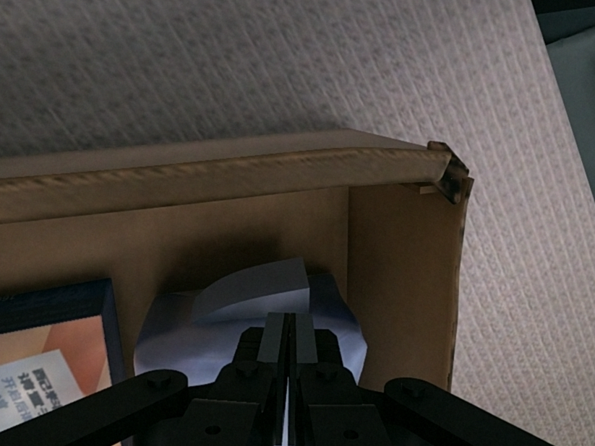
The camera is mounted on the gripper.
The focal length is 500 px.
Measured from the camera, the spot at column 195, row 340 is 19.6 cm away.
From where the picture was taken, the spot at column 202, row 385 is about 11.4 cm away.
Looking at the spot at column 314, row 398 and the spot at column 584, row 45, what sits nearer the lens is the spot at column 314, row 398.
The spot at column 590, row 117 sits 50.1 cm from the camera.
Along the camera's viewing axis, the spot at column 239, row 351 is 13.2 cm out.
